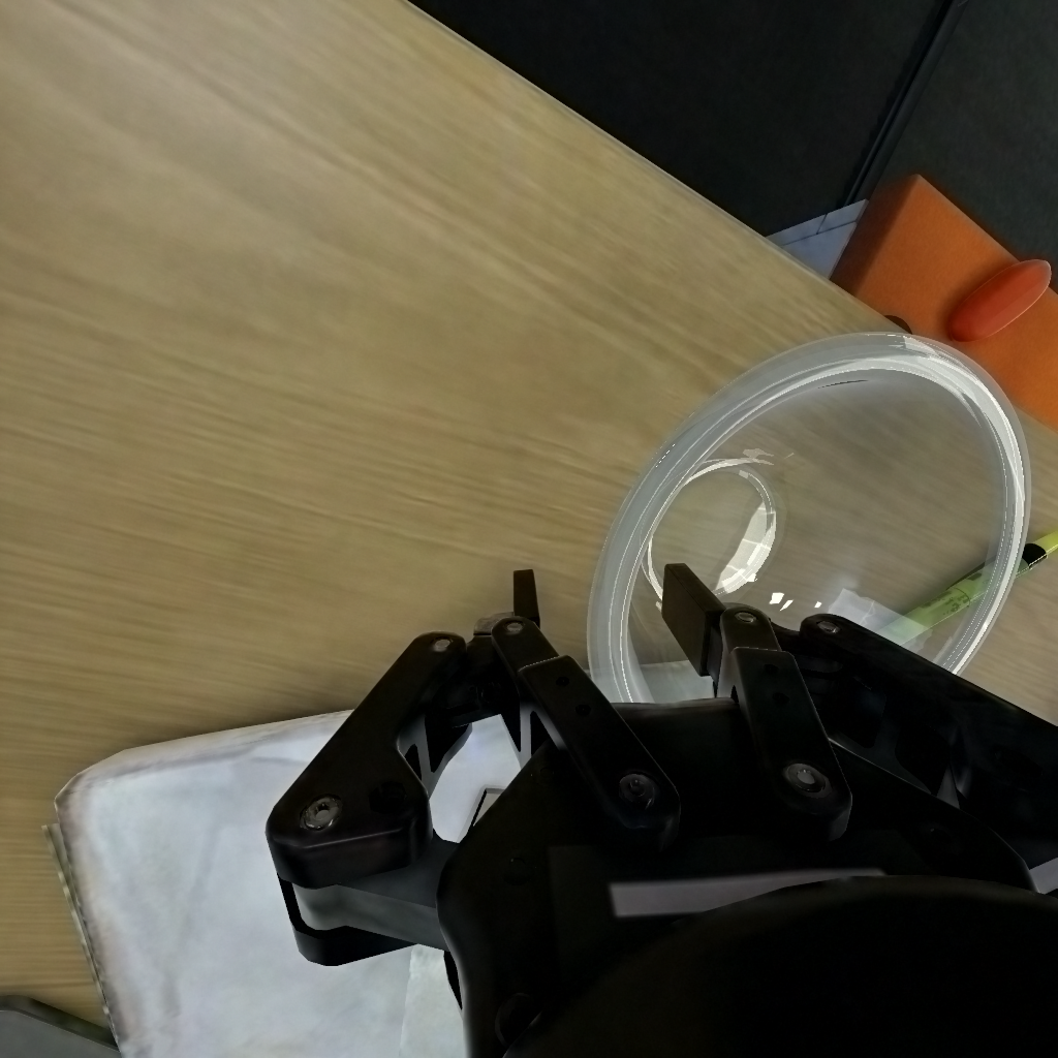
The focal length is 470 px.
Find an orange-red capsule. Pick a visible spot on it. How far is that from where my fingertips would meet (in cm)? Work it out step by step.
Where the fingertips would meet: at (598, 588), depth ≈ 17.2 cm
Orange-red capsule: at (996, 313), depth ≈ 38.9 cm
Forward = object depth − fingertip depth = 38.9 − 17.2 = 21.7 cm
Right of the fingertips ≈ 36.3 cm
Down from the fingertips ≈ -20.0 cm
Total distance = √(forward² + right² + down²) = √(21.7² + 36.3² + (-20.0)²) = 46.8 cm
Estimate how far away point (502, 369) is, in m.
0.190
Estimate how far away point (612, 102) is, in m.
0.778
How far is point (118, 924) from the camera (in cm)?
17.5
